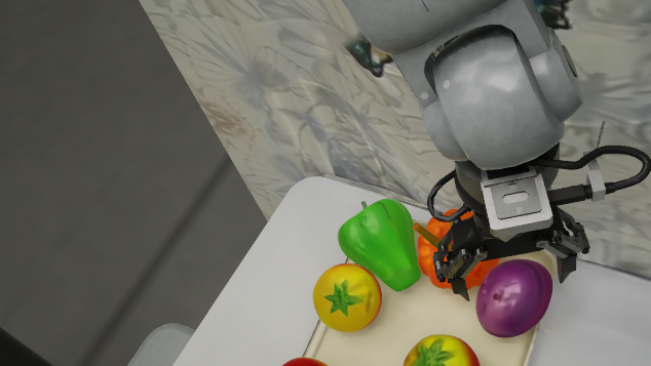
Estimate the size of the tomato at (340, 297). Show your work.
True size ≈ 7.2 cm
Opposite edges: (312, 297), (381, 297)
Apparent size = 381 − 312 = 69 px
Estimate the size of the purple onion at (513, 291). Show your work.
True size ≈ 7.7 cm
Opposite edges: (513, 259), (513, 337)
Apparent size = 337 − 259 = 78 px
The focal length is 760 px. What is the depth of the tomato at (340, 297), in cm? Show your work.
Depth = focal length × true size / apparent size = 760 × 7.2 / 69 = 79.3 cm
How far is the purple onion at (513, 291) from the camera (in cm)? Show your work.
Depth = focal length × true size / apparent size = 760 × 7.7 / 78 = 75.0 cm
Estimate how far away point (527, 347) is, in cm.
74.5
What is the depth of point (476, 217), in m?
0.62
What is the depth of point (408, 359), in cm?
72.6
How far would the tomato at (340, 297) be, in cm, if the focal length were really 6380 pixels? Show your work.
Depth = focal length × true size / apparent size = 6380 × 7.2 / 69 = 665.7 cm
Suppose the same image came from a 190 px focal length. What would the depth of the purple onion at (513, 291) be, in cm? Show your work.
Depth = focal length × true size / apparent size = 190 × 7.7 / 78 = 18.8 cm
